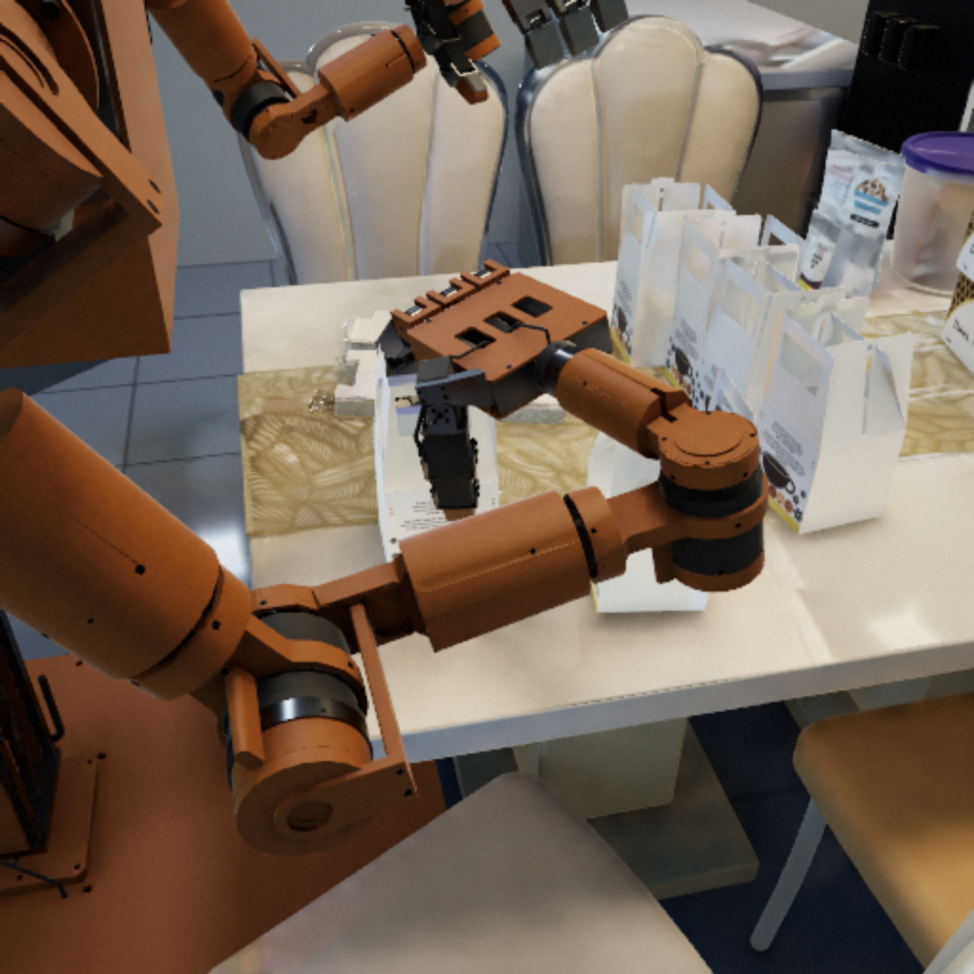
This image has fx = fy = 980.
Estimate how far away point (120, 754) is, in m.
1.234
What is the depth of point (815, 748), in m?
1.094
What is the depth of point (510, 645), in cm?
85.2
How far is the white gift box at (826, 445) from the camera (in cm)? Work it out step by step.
True size ≈ 23.1 cm
Opposite edges: (815, 530), (848, 298)
Apparent size = √((848 - 815)² + (530 - 298)²) = 234 px
Distance from the camera = focal length · true size / apparent size = 980 · 23.1 / 234 = 96.7 cm
